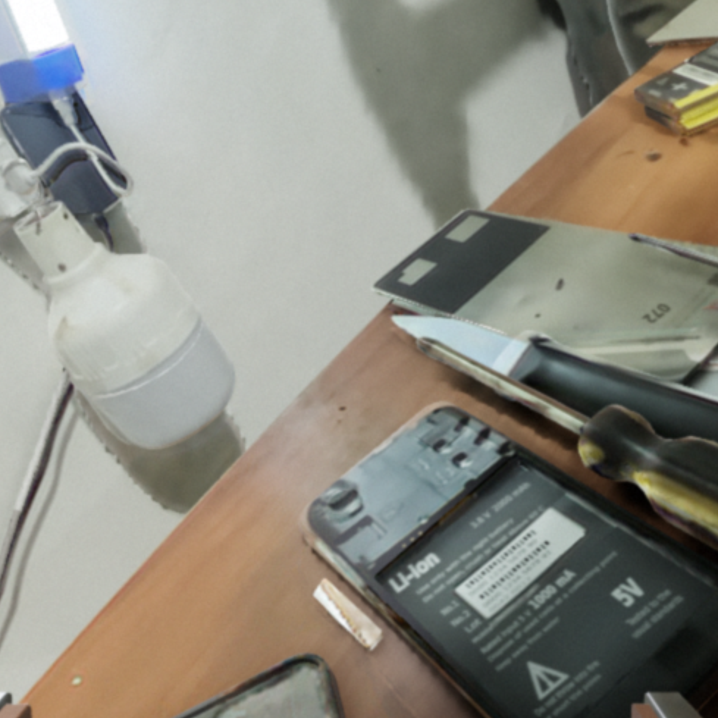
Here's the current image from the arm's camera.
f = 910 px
Measured from the camera, the white bulb seen at column 100, row 323 is 16.6 inches away.
The distance separating the black phone seen at column 499, row 615 and the point at column 219, row 618 is roughly 3.5 inches.
A straight line from the battery seen at column 684, row 88 to the white bulb seen at column 100, row 323 would be 11.0 inches long.
Given the black phone seen at column 499, row 615 and the battery seen at column 684, row 88, the farther one from the lens is the battery.
The point at column 665, row 219 appears at a camera distance of 13.2 inches.
By my estimate, the point at column 63, row 413 is 19.8 inches from the camera.
Looking through the camera, the point at column 376, row 300 is about 27.3 inches away.
Between the point at column 690, row 175 and the point at column 63, row 413, the distance is 13.5 inches.
